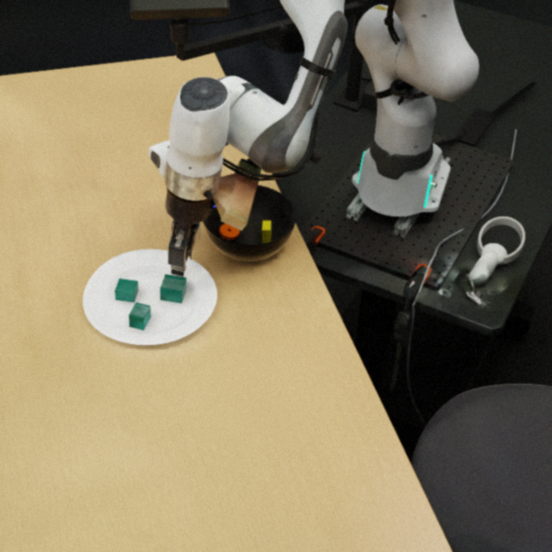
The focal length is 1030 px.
Prompt: Seen from the camera, which is farther off, the green block seen at (143, 316) or the white gadget seen at (485, 263)?
Response: the white gadget

Prompt: Seen from the camera, which is farther off, the point at (352, 140) or the point at (122, 336)?
Response: the point at (352, 140)

Prompt: Seen from the camera, which is farther off, the point at (438, 279) or the point at (12, 398)?
Response: the point at (438, 279)

Prompt: Which is farther from the spot the photo was taken from, the point at (122, 259) or the point at (360, 445)?
Response: the point at (122, 259)

Prompt: Where along the depth axis is the point at (233, 401), counting from the camera? Measure in feet.
Response: 5.4 feet

Prompt: Could you tell me how far apart the white gadget seen at (485, 263) and the green block seen at (143, 316) really are? Measure in feet.
Response: 2.3 feet

